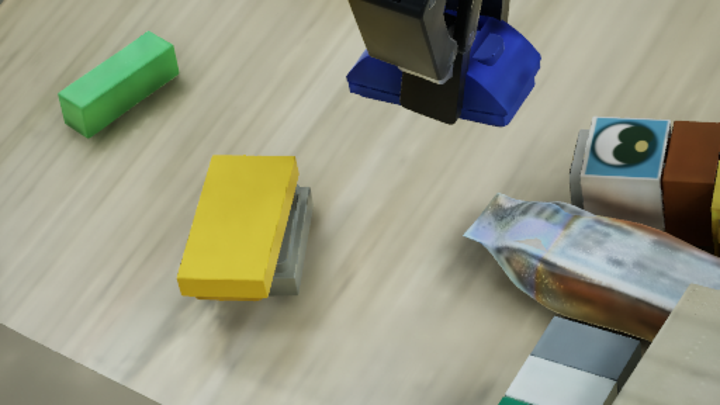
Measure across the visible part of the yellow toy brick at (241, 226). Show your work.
Physical span ≈ 3.3 cm
Edges: (195, 215), (282, 237)
Span in the image = sqrt((282 - 195)^2 + (237 - 215)^2) = 90 px
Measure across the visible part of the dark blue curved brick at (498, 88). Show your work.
Physical span ≈ 3.7 cm
Edges: (490, 125), (512, 26)
Span in the image = sqrt((512 - 490)^2 + (125 - 26)^2) = 101 px
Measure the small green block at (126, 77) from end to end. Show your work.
Physical span ≈ 5.3 cm
Edges: (64, 122), (172, 45)
Span in the image = sqrt((172 - 64)^2 + (122 - 45)^2) = 133 px
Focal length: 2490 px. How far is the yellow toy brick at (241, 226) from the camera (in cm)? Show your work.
Depth = focal length * physical span / span in the image = 2490 * 3.3 / 90 = 91.3 cm
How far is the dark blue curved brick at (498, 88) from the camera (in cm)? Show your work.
Depth = focal length * physical span / span in the image = 2490 * 3.7 / 101 = 91.2 cm
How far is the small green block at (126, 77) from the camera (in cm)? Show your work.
Depth = focal length * physical span / span in the image = 2490 * 5.3 / 133 = 99.2 cm
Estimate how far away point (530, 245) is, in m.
0.873
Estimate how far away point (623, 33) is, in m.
0.982
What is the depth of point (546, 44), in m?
0.984
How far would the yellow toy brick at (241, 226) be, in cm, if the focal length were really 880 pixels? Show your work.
Depth = focal length * physical span / span in the image = 880 * 3.3 / 90 = 32.3 cm
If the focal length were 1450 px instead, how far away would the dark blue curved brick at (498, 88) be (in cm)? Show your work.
Depth = focal length * physical span / span in the image = 1450 * 3.7 / 101 = 53.1 cm
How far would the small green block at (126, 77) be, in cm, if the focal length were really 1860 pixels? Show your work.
Depth = focal length * physical span / span in the image = 1860 * 5.3 / 133 = 74.1 cm
